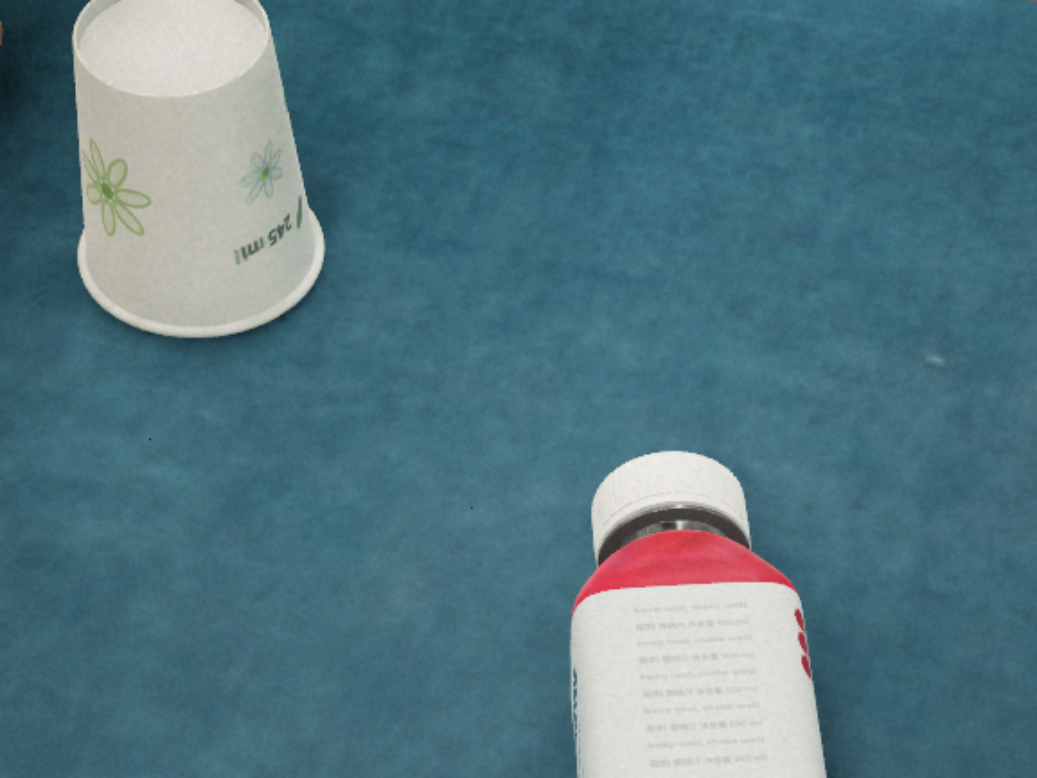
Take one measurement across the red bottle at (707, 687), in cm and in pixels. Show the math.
Real size ≈ 5.9 cm
Opposite edges: (571, 699), (812, 678)
Size in the image = √((812 − 571)² + (699 − 678)²) = 242 px
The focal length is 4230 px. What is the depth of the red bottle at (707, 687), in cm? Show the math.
Distance = focal length × real size ÷ size in the image = 4230 × 5.9 ÷ 242 = 103.1 cm
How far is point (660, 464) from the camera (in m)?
1.09
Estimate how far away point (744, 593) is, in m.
1.04
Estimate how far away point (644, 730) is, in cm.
101.3
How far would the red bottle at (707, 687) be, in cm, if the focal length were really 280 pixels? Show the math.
Distance = focal length × real size ÷ size in the image = 280 × 5.9 ÷ 242 = 6.8 cm
